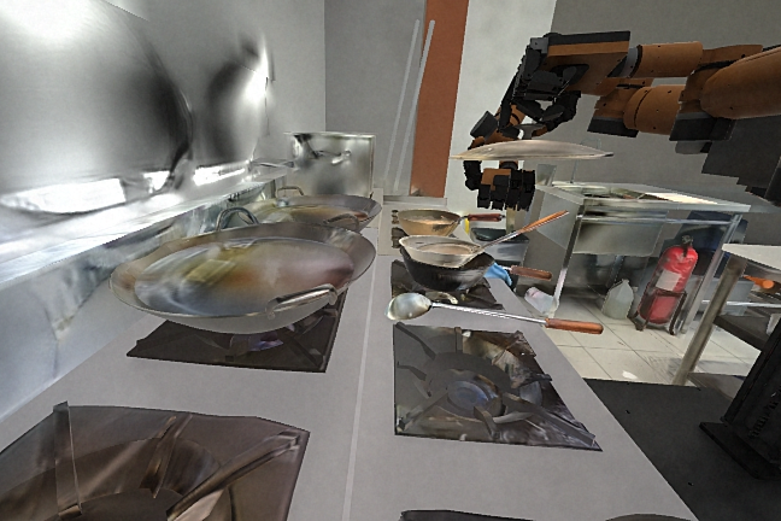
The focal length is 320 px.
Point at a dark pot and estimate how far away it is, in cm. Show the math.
Pixel: (433, 281)
Opposite edges: (406, 267), (485, 273)
Size in pixels = √((485 − 406)² + (273 − 267)²) = 79 px
Real size ≈ 21.5 cm
Distance = focal length × real size / size in pixels = 320 × 21.5 / 79 = 87.1 cm
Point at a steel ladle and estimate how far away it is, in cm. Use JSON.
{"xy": [406, 302], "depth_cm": 78.9}
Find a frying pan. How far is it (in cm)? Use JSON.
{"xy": [434, 224], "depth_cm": 128.1}
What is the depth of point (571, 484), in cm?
42.6
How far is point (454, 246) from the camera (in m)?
1.046
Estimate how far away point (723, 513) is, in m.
0.763
